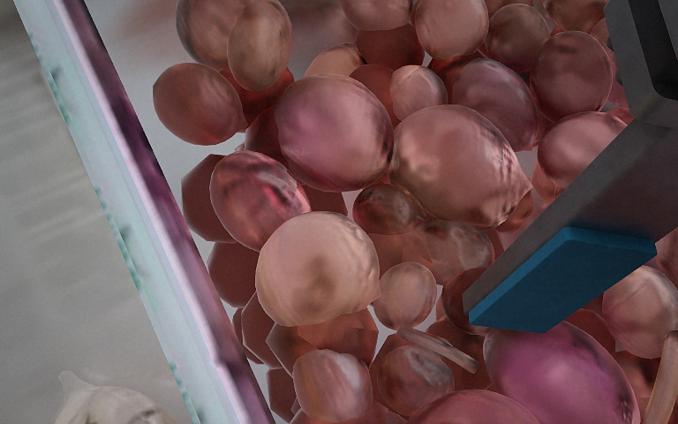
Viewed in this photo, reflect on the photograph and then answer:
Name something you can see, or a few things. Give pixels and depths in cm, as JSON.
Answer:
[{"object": "shallot", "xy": [315, 123], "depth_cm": 24.0}]

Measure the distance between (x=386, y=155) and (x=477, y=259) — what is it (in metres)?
0.048

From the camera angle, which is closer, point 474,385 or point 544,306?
point 544,306

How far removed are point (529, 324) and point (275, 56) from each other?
126 mm

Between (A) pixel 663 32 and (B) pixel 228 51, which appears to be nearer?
(A) pixel 663 32

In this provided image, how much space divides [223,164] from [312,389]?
7.6 cm

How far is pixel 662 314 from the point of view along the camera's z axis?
0.795 ft

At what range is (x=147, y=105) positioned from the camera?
0.342m

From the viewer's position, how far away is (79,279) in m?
0.319

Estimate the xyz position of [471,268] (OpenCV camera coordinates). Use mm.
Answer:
(46, 20, 246)

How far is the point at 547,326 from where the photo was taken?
0.180 metres

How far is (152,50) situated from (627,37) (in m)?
0.277

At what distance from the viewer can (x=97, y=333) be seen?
0.315 m

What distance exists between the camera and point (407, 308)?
0.226 metres

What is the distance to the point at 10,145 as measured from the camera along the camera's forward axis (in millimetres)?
329

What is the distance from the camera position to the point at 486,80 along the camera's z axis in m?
0.292

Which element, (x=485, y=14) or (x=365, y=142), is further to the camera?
(x=485, y=14)

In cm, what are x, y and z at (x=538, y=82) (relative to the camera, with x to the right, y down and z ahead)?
(8.6, -5.6, 30.6)
